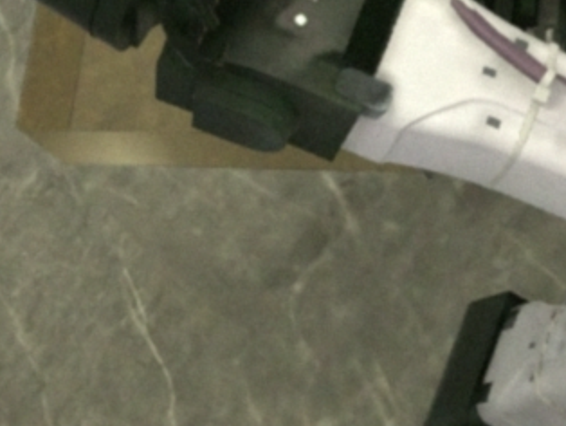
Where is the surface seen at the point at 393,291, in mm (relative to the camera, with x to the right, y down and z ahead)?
(63, 45, 1336)

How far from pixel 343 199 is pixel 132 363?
15.6cm

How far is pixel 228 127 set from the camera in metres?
0.862

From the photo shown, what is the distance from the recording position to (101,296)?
4.438ft

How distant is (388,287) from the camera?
1337 millimetres

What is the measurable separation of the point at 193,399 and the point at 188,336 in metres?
0.038

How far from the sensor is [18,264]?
53.77 inches

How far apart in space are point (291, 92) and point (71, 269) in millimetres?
536

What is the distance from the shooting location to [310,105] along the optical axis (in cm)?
85.0

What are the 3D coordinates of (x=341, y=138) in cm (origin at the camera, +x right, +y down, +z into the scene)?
(2.2, -2.8, 86.7)

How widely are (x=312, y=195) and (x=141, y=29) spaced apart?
498 mm

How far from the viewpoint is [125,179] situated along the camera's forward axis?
1381 millimetres

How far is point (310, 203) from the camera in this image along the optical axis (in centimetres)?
136.3

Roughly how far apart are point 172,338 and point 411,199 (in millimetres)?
161

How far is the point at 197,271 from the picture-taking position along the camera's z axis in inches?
53.26

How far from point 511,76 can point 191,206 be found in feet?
1.759

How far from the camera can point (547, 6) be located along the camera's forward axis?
1.175m

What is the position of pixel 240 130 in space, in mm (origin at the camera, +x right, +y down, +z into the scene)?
(-16, -30, 860)
